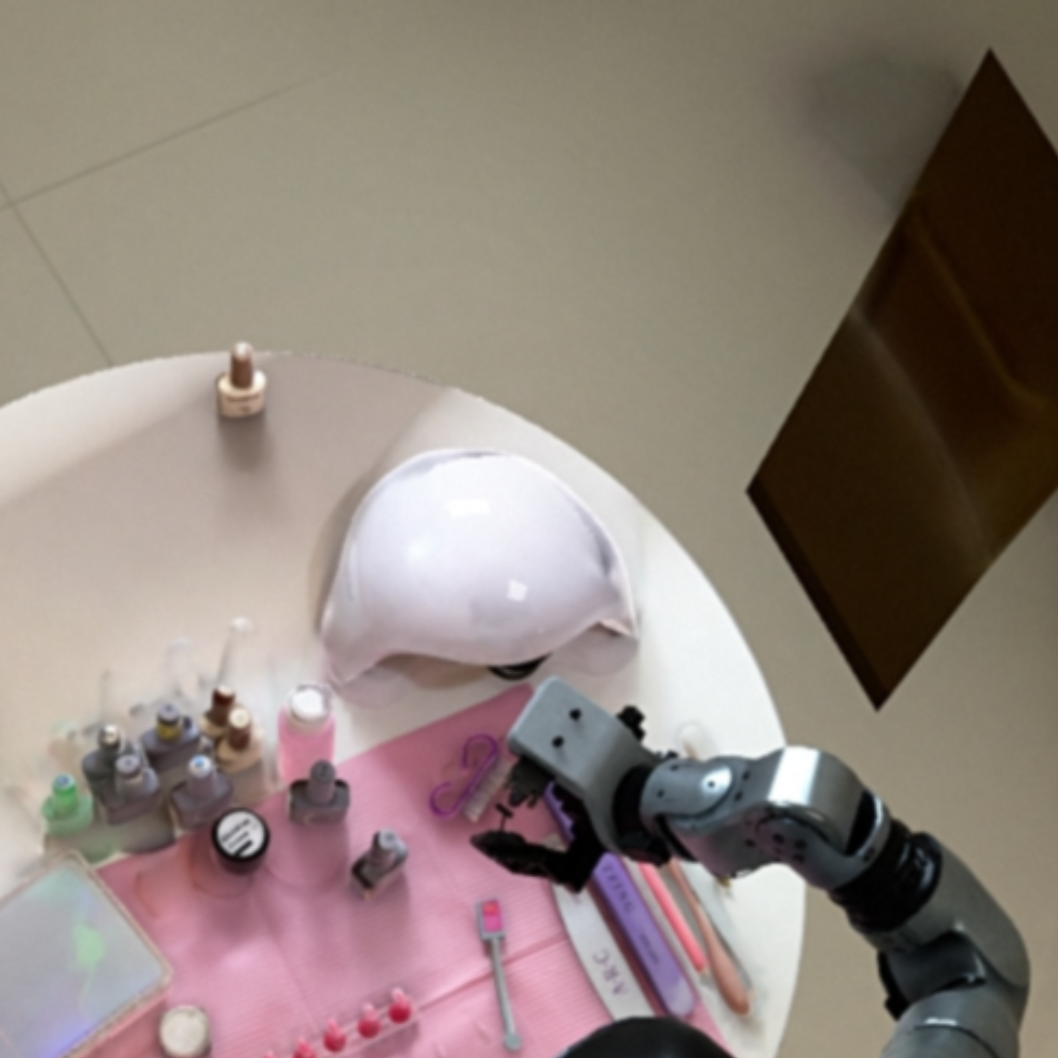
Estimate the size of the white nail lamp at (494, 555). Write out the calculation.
True size ~ 18.3 cm
Edge pixels: (336, 571), (615, 543)
Size in the image = sqrt((615 - 336)**2 + (571 - 543)**2) = 280 px
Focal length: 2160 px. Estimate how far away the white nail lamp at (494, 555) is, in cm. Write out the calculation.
Depth = focal length * true size / size in the image = 2160 * 18.3 / 280 = 141.2 cm
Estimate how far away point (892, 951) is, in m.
1.186
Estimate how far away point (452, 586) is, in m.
1.347
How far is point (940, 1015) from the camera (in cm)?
110.8
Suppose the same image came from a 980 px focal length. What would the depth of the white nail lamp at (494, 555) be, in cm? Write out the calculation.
Depth = focal length * true size / size in the image = 980 * 18.3 / 280 = 64.0 cm
